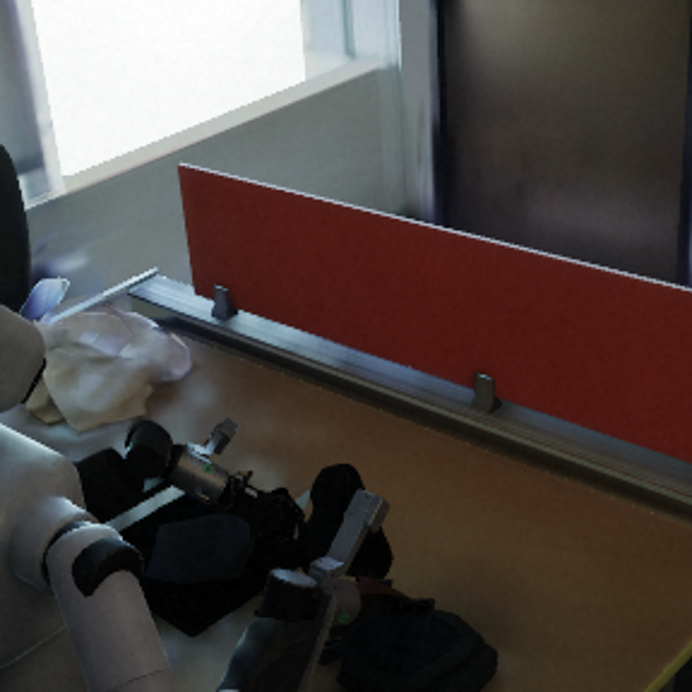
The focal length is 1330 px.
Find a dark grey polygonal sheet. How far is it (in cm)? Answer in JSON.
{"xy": [212, 558], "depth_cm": 218.9}
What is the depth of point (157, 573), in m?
2.176
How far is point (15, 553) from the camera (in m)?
1.483
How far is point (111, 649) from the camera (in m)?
1.394
